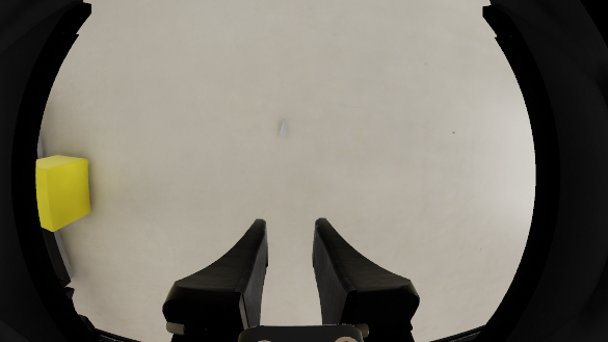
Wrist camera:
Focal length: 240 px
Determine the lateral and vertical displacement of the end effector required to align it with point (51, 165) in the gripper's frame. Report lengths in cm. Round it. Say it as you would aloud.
left by twenty-two centimetres, then up by four centimetres
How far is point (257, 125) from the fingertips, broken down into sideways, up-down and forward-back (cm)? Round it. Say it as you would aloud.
left by three centimetres, then up by four centimetres, then forward by nine centimetres
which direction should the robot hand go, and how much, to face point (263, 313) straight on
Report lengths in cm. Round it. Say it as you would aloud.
left by three centimetres, then down by fourteen centimetres
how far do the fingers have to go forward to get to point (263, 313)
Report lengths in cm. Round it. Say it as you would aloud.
five centimetres
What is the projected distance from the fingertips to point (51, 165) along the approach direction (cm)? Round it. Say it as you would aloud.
four centimetres
